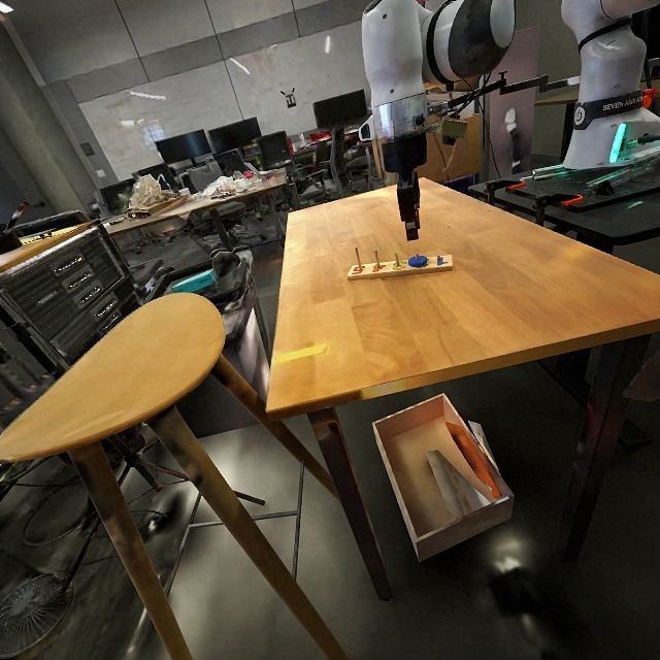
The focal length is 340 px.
Find the depth of the point at column 596, row 36.
~72.1cm
i need the depth for the point at column 599, row 213
~71.3cm
what is distance of the point at column 111, row 360 to the camera
~63.4cm
What's the depth to the point at column 388, row 121?
~53.4cm
Give me the range from the camera to the stool at column 119, row 393.
~52.2cm
How far from the camera would you say the point at column 349, row 367 is?
~48.6cm
